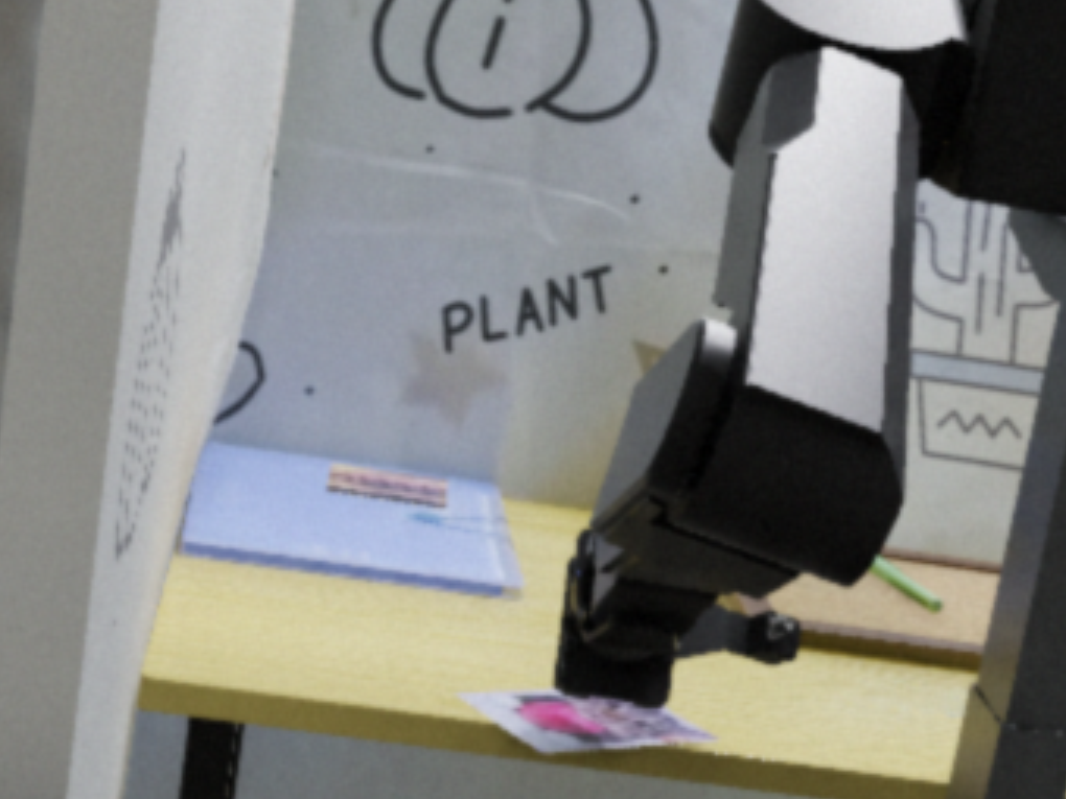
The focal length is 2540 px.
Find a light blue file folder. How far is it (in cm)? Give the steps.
Pixel: (371, 543)
Edges: (191, 498), (513, 544)
Span in pixels = sqrt((513 - 191)^2 + (544 - 498)^2) = 325 px
True span: about 24.8 cm
Distance = focal length * true span / span in pixels = 2540 * 24.8 / 325 = 193.8 cm
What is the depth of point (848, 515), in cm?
108.8
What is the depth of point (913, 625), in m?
1.949
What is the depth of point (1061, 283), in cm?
134.2
